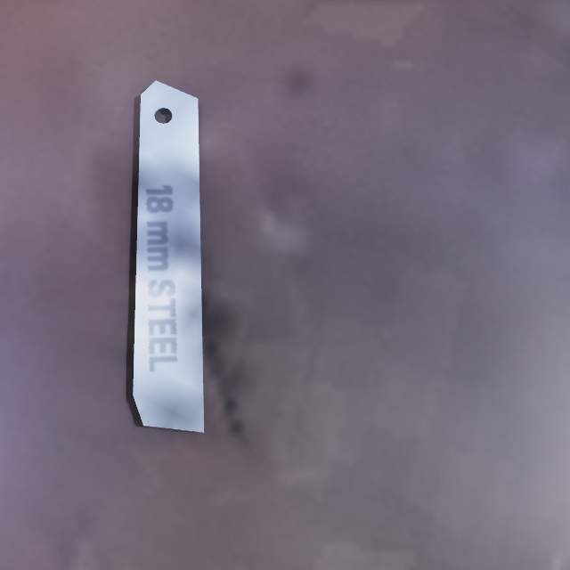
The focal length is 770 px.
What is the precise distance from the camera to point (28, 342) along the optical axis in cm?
19.1

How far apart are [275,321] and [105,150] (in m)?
0.066

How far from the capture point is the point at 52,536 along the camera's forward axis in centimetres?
18.0

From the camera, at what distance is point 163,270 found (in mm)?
199

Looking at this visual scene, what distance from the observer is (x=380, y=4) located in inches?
9.27

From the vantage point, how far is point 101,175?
207mm

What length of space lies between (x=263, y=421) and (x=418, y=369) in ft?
0.143

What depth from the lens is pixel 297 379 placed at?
0.651ft

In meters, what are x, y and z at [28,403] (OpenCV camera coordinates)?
(-0.062, 0.029, 0.187)

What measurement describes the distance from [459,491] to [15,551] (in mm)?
108

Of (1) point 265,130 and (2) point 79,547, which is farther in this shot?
(1) point 265,130

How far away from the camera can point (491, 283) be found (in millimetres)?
214

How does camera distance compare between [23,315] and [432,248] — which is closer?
[23,315]

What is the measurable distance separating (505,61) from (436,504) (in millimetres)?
134

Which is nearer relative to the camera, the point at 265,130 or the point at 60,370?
the point at 60,370

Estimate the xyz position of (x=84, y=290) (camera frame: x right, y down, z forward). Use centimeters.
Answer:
(-5.1, 0.1, 19.7)

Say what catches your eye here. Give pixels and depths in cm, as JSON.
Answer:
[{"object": "flat silver strip", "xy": [168, 274], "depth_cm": 19.9}]

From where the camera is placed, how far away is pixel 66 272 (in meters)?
0.198
